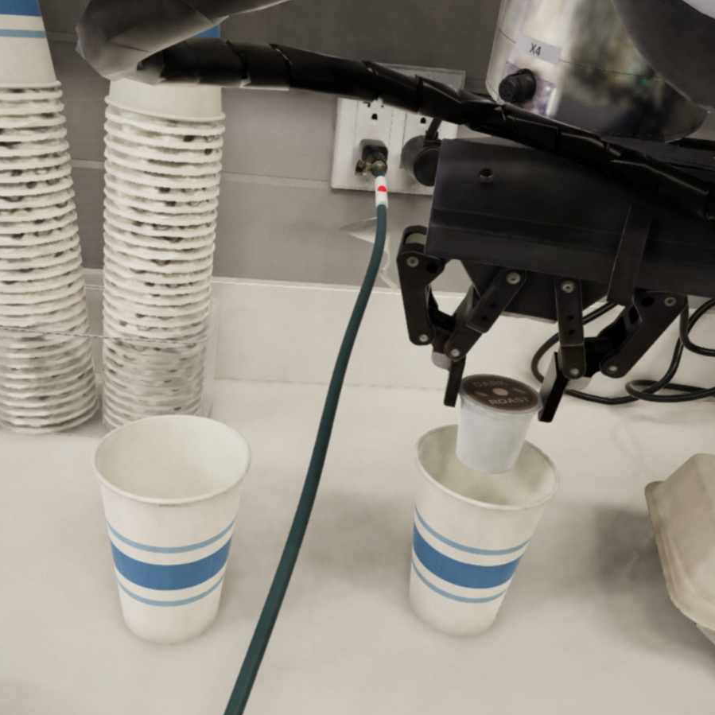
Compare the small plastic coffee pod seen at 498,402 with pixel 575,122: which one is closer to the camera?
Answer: pixel 575,122
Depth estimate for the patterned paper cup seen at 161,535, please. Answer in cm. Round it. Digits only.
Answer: 36
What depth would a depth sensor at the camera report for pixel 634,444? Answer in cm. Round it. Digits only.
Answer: 71
